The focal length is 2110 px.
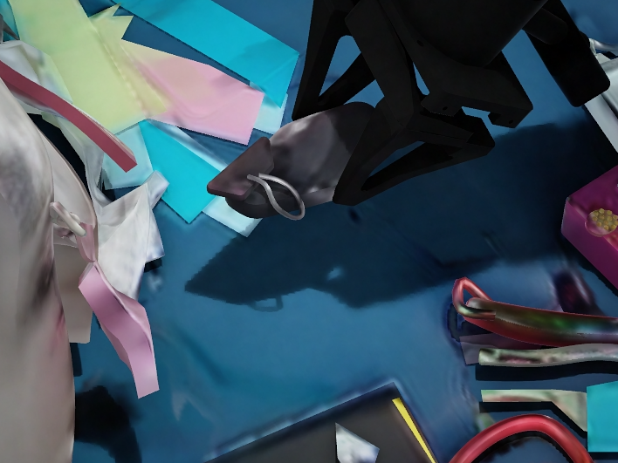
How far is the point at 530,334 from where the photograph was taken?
1051mm

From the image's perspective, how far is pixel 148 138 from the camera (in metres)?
1.142

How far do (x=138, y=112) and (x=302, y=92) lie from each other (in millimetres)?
143

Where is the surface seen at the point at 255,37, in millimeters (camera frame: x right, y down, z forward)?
(-30, -109, 1182)

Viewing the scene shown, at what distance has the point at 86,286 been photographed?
0.954 meters

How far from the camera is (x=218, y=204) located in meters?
1.118

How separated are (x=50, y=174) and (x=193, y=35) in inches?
11.68

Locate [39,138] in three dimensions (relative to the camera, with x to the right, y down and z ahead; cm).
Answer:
(-11.4, -4.0, 89.6)

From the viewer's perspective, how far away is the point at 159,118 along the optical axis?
1149mm

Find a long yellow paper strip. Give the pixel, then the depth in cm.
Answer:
(77, 56), 117.1 cm

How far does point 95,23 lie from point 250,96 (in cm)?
10.2

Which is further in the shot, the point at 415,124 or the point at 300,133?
the point at 300,133

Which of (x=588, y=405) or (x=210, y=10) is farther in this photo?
(x=210, y=10)

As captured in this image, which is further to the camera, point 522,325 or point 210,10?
point 210,10

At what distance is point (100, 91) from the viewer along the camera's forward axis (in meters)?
1.157

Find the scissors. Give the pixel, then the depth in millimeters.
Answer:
(464, 458), 1021 millimeters

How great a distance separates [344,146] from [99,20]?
0.709ft

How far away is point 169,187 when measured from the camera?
1124 mm

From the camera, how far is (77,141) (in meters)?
1.125
